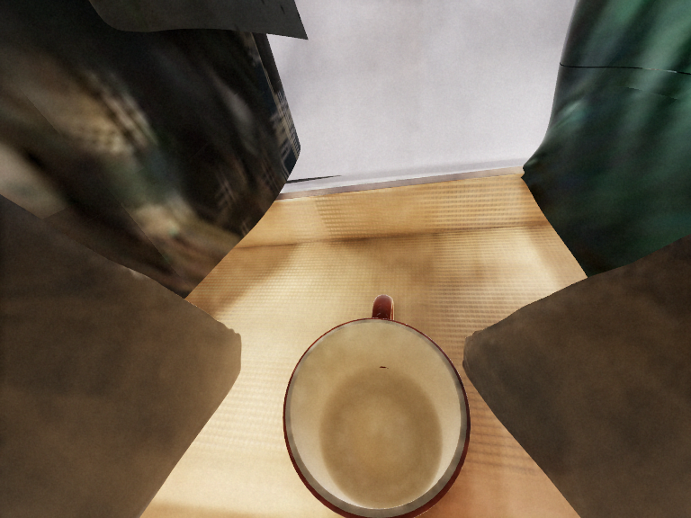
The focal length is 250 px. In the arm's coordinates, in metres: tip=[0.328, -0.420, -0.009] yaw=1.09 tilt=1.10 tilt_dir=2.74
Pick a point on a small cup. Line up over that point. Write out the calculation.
Small cup: pixel (363, 429)
Spot straight below the gripper: (373, 409)
Error right in the picture ~ -0.005 m
Error up in the picture ~ -0.008 m
Picture right, in the arm's axes = (cos(yaw), sin(yaw)) = (cos(1.09), sin(1.09)) = (0.462, 0.887)
Picture up, in the arm's axes = (-sin(yaw), cos(yaw)) = (-0.887, 0.462)
Move = error right * picture right + error up * picture up = -0.005 * (0.462, 0.887) + (-0.008) * (-0.887, 0.462) = (0.005, -0.008) m
Goal = tip + move = (0.328, -0.420) + (0.005, -0.008) = (0.333, -0.428) m
Distance to move = sqrt(0.005**2 + (-0.008)**2) = 0.009 m
Lined up before the move (within 0.02 m)? 0.009 < 0.02, so yes
